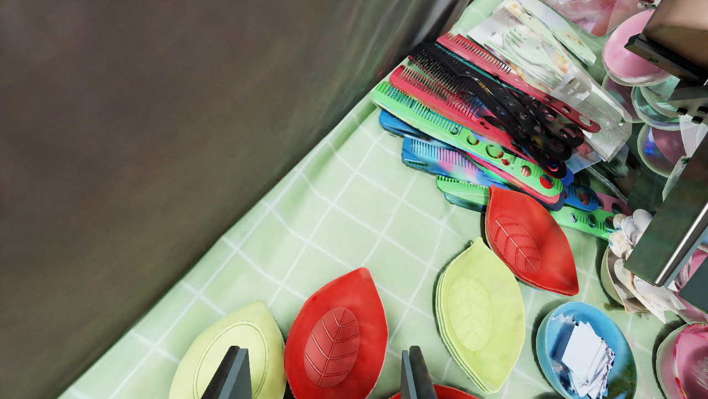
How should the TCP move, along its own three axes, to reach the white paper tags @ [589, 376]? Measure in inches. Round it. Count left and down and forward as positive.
(-8, 5, 5)

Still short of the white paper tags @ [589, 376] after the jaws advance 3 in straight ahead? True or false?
True.

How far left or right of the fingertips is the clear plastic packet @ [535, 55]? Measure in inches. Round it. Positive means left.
-8

